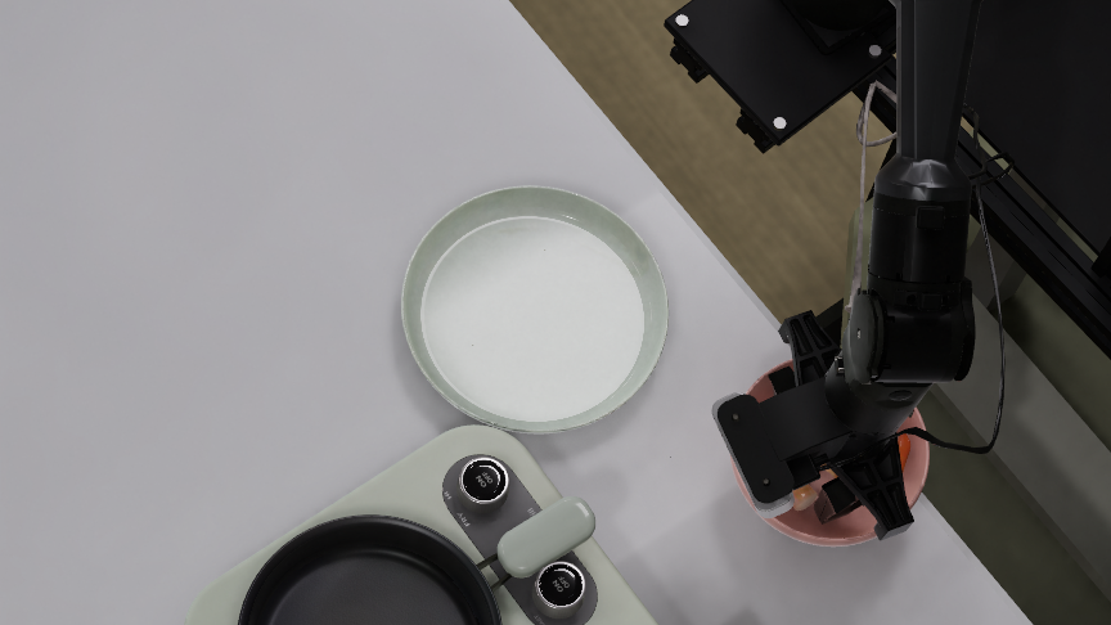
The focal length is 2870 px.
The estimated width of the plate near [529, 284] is 0.18 m.
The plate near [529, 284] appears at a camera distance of 1.95 m.
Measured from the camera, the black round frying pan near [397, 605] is 1.81 m away.
